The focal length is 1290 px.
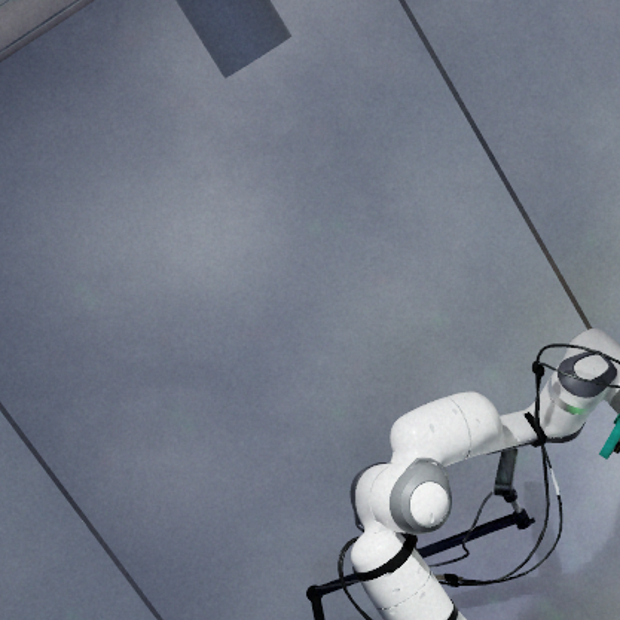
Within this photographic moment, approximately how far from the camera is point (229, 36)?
147.7 centimetres

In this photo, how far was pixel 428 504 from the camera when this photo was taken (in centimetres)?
200.8

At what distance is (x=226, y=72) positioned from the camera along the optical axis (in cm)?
150.4

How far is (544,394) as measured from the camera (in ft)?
7.46
